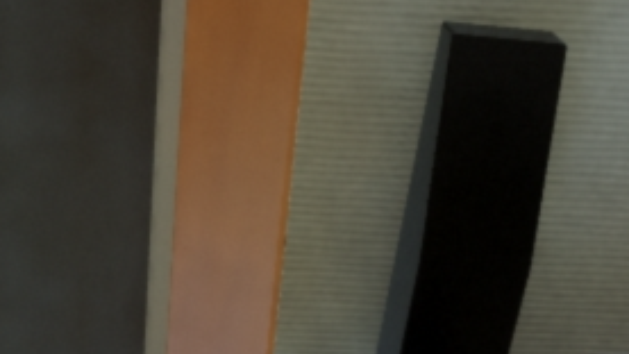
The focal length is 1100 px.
**Depth to pixel x=523, y=53, please.**
65.5 centimeters.

**Kindly provide the distance between pixel x=178, y=216 and pixel x=577, y=96.**
57.2 centimeters.

**Depth-wise, pixel x=178, y=216 or pixel x=468, y=207: which comes first?**
Pixel x=178, y=216.

**Pixel x=577, y=96 or pixel x=278, y=271, which one's closer?**
Pixel x=278, y=271.

**Camera distance of pixel x=559, y=187?**
79.0 centimeters.

